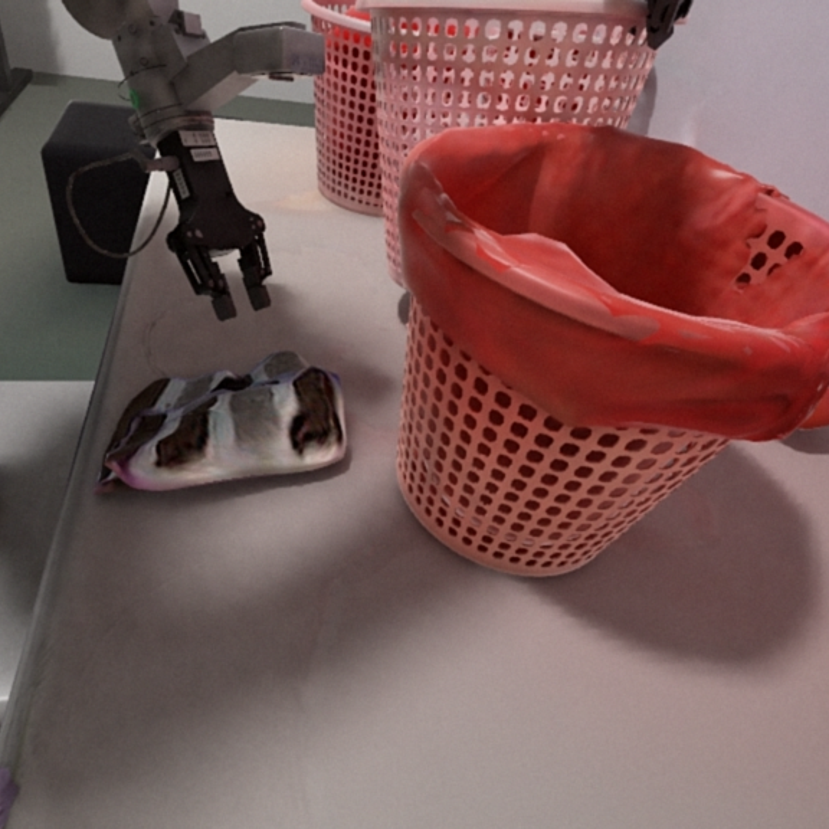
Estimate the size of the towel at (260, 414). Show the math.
Actual size ≈ 20.5 cm
Endpoints: (112, 435), (343, 403)
Size in the image = √((343 − 112)² + (435 − 403)²) = 233 px
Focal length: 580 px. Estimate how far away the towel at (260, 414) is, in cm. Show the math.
Depth = focal length × actual size / size in the image = 580 × 20.5 / 233 = 51.0 cm
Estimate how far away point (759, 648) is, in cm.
44.0
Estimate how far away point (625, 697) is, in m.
0.396
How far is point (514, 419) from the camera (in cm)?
33.7
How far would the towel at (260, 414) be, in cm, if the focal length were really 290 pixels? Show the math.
Depth = focal length × actual size / size in the image = 290 × 20.5 / 233 = 25.5 cm
